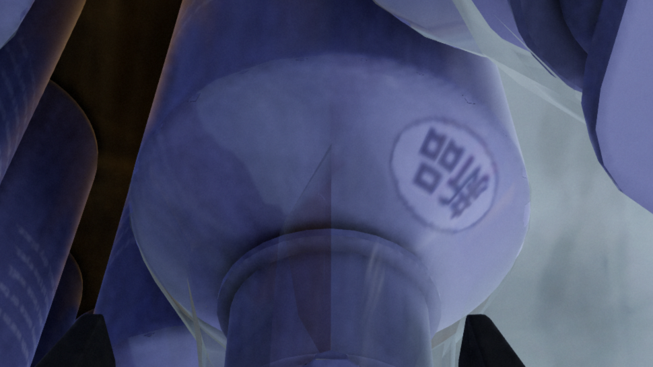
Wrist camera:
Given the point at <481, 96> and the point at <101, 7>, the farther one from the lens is the point at <101, 7>.
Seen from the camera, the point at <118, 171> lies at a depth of 35 cm.
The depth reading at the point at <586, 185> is 117 cm.
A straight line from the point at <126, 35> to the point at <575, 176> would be 95 cm long.
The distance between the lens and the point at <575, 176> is 116 cm.
